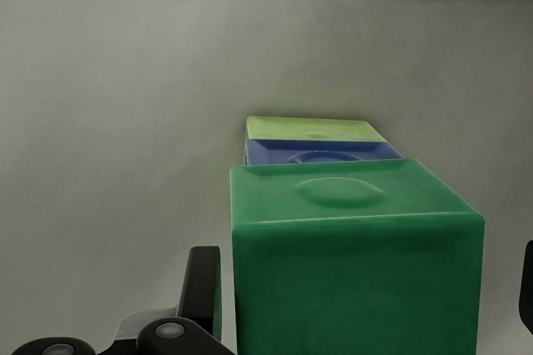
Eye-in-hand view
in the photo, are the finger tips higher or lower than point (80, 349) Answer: higher
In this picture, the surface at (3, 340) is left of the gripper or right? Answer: left
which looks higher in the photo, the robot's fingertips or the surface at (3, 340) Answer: the robot's fingertips
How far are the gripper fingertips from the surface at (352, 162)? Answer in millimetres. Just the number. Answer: 30
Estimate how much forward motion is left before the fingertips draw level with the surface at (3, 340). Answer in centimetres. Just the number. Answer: 12.7
